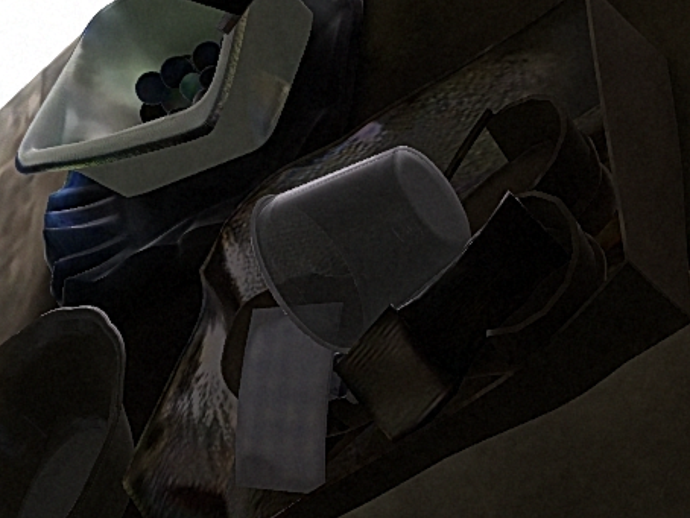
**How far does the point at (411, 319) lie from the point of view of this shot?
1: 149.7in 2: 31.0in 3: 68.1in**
2

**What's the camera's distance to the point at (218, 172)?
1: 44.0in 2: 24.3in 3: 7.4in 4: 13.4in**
1

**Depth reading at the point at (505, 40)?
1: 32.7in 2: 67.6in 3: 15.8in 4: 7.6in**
1

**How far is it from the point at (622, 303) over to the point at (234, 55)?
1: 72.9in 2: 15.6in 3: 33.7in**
2

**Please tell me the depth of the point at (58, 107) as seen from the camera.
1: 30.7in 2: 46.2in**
2

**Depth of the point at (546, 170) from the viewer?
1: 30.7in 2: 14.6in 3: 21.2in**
1

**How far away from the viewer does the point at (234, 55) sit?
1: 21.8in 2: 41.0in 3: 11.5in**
2

